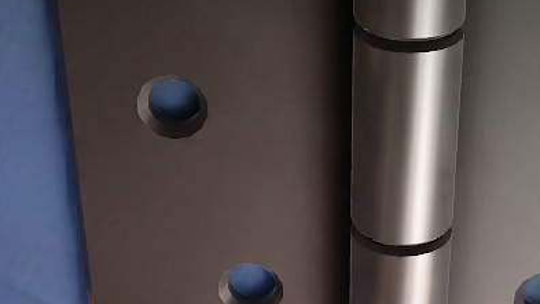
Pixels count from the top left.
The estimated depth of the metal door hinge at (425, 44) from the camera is 122 mm.
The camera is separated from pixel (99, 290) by 151 mm.
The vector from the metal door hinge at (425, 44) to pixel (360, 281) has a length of 31 mm.
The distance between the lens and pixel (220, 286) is 149 mm.
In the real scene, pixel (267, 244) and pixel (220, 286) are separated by 9 mm, point to point.
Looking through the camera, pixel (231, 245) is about 146 mm away.
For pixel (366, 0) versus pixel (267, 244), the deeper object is pixel (267, 244).
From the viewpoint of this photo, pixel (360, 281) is 138 mm away.
